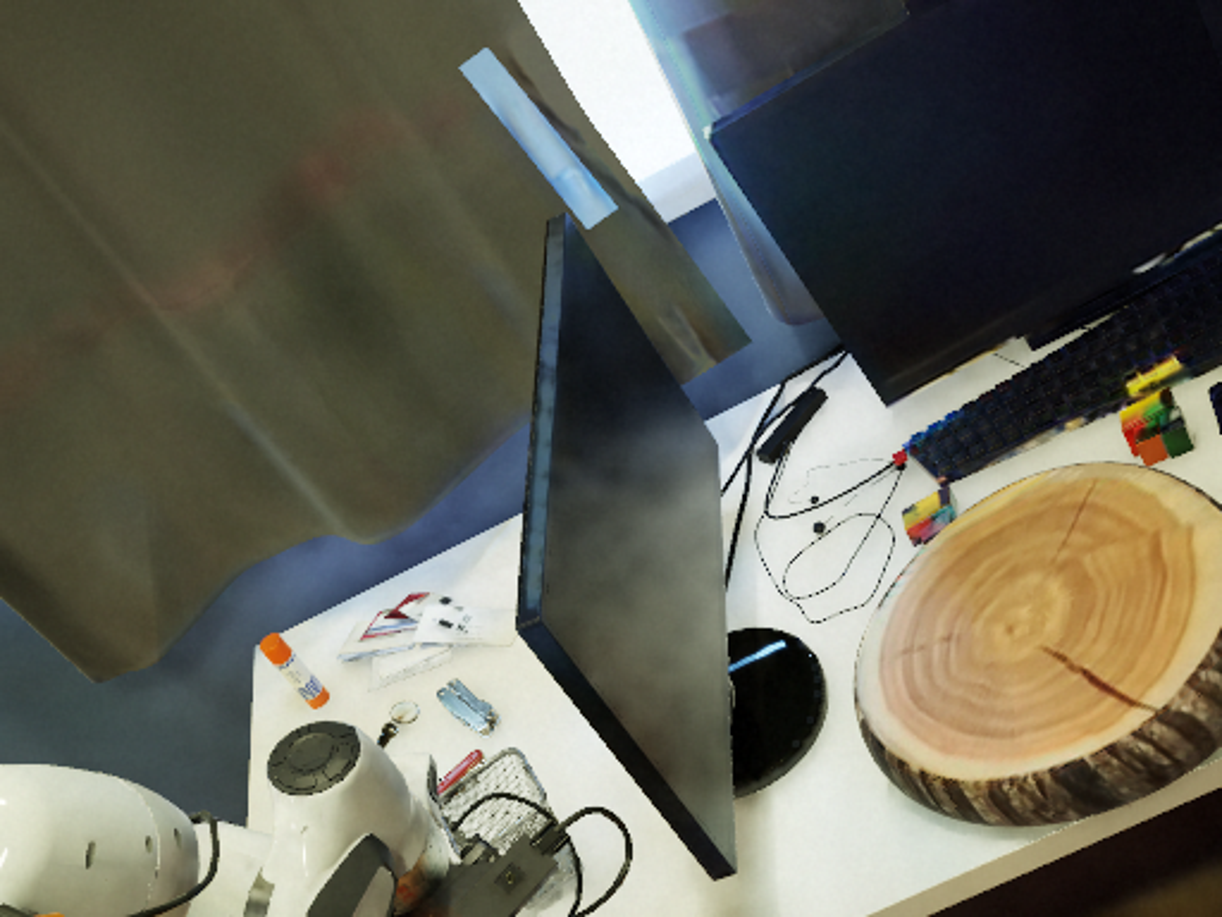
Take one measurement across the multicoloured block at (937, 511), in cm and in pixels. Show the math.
Actual size ~ 6.0 cm
Edges: (904, 530), (956, 501)
Size in the image = sqrt((956 - 904)**2 + (530 - 501)**2) = 60 px
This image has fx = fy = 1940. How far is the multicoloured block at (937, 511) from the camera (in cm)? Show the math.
Distance = focal length * actual size / size in the image = 1940 * 6.0 / 60 = 194.0 cm
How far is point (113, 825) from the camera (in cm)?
111.7
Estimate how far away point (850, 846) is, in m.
1.682
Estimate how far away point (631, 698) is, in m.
1.502
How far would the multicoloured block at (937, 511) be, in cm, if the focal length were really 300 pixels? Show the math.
Distance = focal length * actual size / size in the image = 300 * 6.0 / 60 = 30.0 cm
